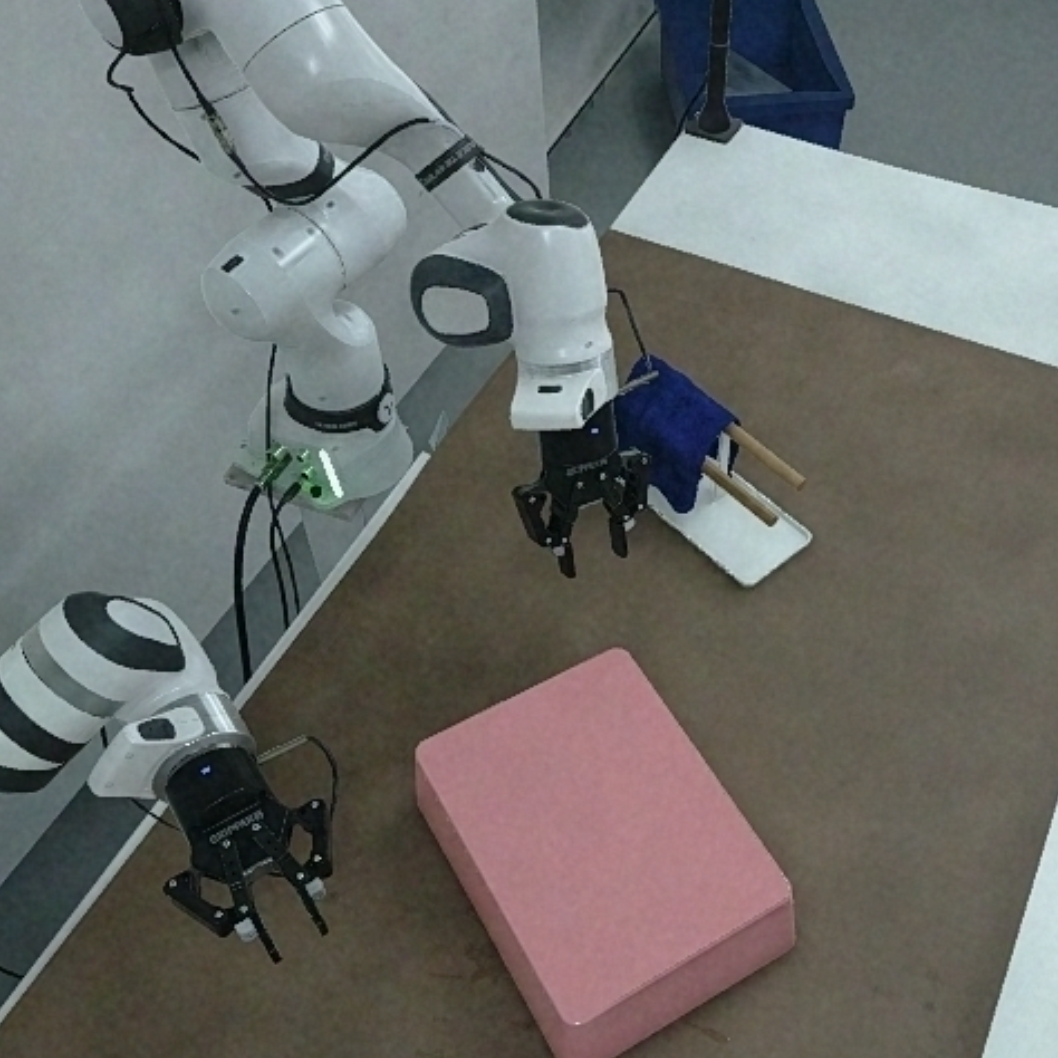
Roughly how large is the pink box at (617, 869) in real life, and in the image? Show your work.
Real size ≈ 32.7 cm
Endpoints: (521, 692), (693, 1008)
Size in the image = √((693 − 521)² + (1008 − 692)²) = 360 px
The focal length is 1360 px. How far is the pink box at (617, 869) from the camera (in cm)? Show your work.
Distance from the camera = focal length × real size ÷ size in the image = 1360 × 32.7 ÷ 360 = 123.5 cm
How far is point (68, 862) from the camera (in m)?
2.066
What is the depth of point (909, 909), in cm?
127.8
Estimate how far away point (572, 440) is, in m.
1.244
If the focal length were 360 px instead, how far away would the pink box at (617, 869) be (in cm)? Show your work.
Distance from the camera = focal length × real size ÷ size in the image = 360 × 32.7 ÷ 360 = 32.7 cm
